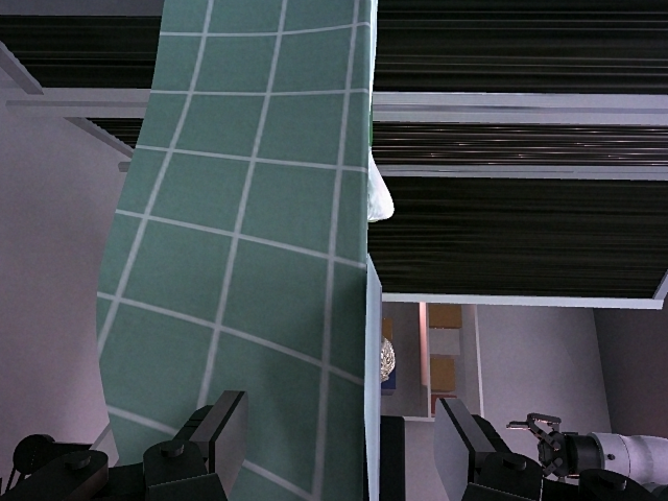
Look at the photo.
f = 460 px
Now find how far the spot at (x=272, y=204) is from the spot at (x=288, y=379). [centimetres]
Just about 7.6 centimeters.
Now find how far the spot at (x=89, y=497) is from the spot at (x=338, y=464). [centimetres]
Just about 9.0 centimeters.
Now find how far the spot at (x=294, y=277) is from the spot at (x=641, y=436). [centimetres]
Just about 101.4 centimeters.
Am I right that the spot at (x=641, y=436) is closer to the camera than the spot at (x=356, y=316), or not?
No.
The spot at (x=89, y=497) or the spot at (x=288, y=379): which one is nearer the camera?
That would be the spot at (x=89, y=497).
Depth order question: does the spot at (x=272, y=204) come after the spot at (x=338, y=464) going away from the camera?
Yes.
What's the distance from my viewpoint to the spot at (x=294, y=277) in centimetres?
Roughly 19.3 centimeters.
